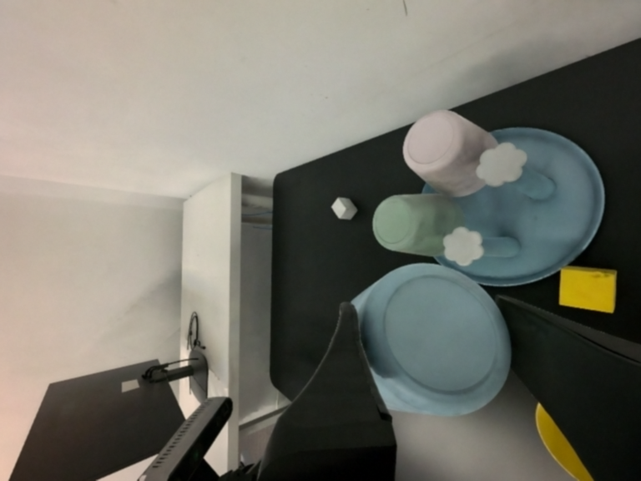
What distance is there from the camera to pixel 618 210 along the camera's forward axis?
0.778 ft

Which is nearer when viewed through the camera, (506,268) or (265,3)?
(265,3)

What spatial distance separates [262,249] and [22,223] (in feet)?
2.949

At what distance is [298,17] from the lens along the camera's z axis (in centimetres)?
22.3

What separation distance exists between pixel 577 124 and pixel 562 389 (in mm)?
303

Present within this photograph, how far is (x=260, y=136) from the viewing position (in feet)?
1.557

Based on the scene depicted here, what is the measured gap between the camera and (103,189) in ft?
3.305

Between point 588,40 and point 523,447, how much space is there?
419mm

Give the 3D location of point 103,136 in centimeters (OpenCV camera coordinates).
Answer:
(-42.1, -20.2, 49.9)

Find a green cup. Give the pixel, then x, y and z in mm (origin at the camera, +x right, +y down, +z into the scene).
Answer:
(421, 220), at (97, -19, 244)

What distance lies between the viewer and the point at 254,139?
0.487 m

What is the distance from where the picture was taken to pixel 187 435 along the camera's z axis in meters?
0.203

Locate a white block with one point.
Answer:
[340, 207]

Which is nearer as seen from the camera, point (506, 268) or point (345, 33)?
point (345, 33)

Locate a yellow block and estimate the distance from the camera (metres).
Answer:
[574,284], 0.234 metres

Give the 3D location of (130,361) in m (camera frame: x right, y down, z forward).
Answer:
(-0.777, 0.493, 1.051)

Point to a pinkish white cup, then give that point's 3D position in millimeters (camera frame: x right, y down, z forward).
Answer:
[451,135], at (112, -90, 220)

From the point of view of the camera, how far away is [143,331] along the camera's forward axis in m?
1.080

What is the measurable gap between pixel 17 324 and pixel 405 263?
4.124 feet

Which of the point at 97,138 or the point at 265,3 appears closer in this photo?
the point at 265,3

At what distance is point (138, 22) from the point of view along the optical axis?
0.235 meters
